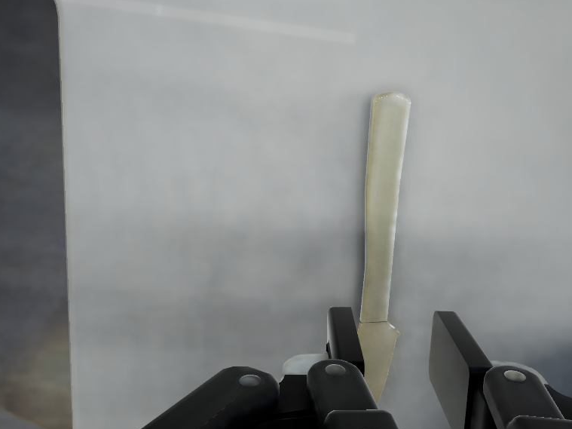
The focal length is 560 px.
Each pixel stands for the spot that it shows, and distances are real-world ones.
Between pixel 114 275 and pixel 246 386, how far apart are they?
10.4 cm

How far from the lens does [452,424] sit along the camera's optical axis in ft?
0.463

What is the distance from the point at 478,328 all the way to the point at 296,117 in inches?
4.07

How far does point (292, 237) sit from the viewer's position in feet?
0.633

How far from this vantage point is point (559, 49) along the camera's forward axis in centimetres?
16.5

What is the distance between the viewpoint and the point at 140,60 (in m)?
0.170

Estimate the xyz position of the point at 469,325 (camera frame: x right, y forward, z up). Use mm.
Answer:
(67, 206, -41)

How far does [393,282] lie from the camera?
7.85 inches

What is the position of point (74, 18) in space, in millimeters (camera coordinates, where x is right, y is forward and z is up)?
(-62, 165, 57)

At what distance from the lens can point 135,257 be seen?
0.198m

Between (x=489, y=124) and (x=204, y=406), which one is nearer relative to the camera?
(x=204, y=406)

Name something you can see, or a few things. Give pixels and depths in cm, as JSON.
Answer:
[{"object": "knife", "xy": [389, 148], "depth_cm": 17.5}]

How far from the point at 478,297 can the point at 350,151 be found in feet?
0.238

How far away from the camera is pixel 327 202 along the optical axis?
187 millimetres

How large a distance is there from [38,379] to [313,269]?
321 millimetres

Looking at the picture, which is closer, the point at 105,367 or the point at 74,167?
the point at 74,167

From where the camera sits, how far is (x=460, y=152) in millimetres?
179

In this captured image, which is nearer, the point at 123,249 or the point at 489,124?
the point at 489,124
